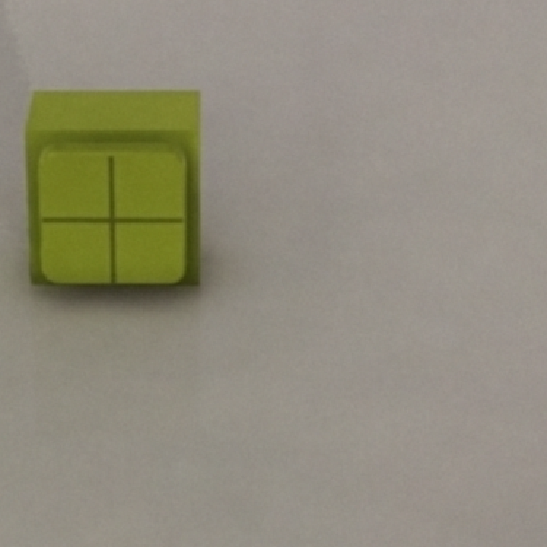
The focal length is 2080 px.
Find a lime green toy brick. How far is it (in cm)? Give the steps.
Location: (108, 218)
Edges: (113, 90), (113, 285)
Span in pixels = 285 - 90 = 195 px
Real span ≈ 3.7 cm
Distance = focal length · real span / span in pixels = 2080 · 3.7 / 195 = 39.5 cm
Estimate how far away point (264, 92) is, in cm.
47.7
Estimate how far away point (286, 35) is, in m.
0.511
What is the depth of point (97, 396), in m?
0.354
